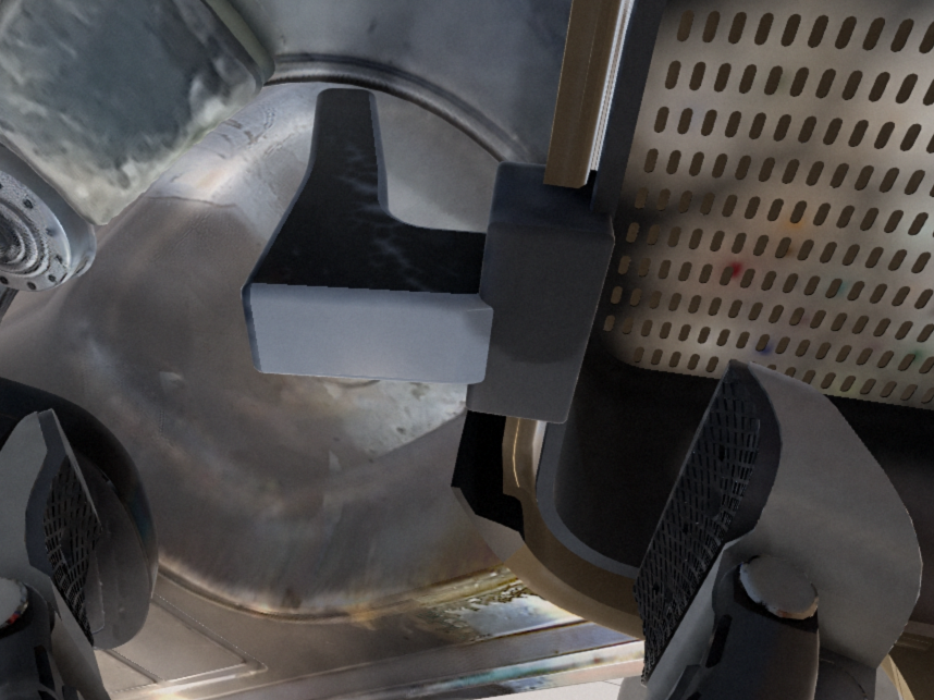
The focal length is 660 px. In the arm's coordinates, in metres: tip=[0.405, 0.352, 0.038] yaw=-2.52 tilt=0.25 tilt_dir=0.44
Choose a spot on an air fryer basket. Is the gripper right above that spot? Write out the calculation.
Air fryer basket: at (422, 318)
Spot straight below the gripper: (409, 311)
Error right in the picture: about 0.003 m
Error up in the picture: about -0.002 m
Picture right, in the arm's axes = (cos(yaw), sin(yaw)) = (cos(-2.52), sin(-2.52)) = (-0.813, -0.582)
Picture up, in the arm's axes = (-sin(yaw), cos(yaw)) = (0.582, -0.813)
Move = error right * picture right + error up * picture up = 0.003 * (-0.813, -0.582) + (-0.002) * (0.582, -0.813) = (-0.004, 0.000) m
Target = tip + move = (0.405, 0.352) + (-0.004, 0.000) = (0.401, 0.352) m
Distance to move = sqrt((-0.004)^2 + 0.000^2) = 0.004 m
Lined up (within 0.02 m)? 0.004 < 0.02, so yes
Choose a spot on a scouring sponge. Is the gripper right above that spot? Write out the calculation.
Scouring sponge: at (102, 99)
Spot straight below the gripper: (409, 311)
Error right in the picture: about -0.149 m
Error up in the picture: about 0.006 m
Picture right, in the arm's axes = (cos(yaw), sin(yaw)) = (cos(-2.52), sin(-2.52)) = (-0.813, -0.582)
Picture up, in the arm's axes = (-sin(yaw), cos(yaw)) = (0.582, -0.813)
Move = error right * picture right + error up * picture up = -0.149 * (-0.813, -0.582) + 0.006 * (0.582, -0.813) = (0.125, 0.082) m
Target = tip + move = (0.405, 0.352) + (0.125, 0.082) = (0.530, 0.434) m
Distance to move = sqrt(0.125^2 + 0.082^2) = 0.149 m
Lined up (within 0.02 m)? 0.149 >= 0.02, so no
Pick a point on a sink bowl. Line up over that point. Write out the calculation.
Sink bowl: at (378, 602)
Spot straight below the gripper: (409, 311)
Error right in the picture: about -0.051 m
Error up in the picture: about -0.360 m
Picture right, in the arm's axes = (cos(yaw), sin(yaw)) = (cos(-2.52), sin(-2.52)) = (-0.813, -0.582)
Picture up, in the arm's axes = (-sin(yaw), cos(yaw)) = (0.582, -0.813)
Move = error right * picture right + error up * picture up = -0.051 * (-0.813, -0.582) + (-0.360) * (0.582, -0.813) = (-0.168, 0.322) m
Target = tip + move = (0.405, 0.352) + (-0.168, 0.322) = (0.237, 0.674) m
Distance to move = sqrt((-0.168)^2 + 0.322^2) = 0.363 m
Lined up to begin with (within 0.02 m)? 0.363 >= 0.02, so no
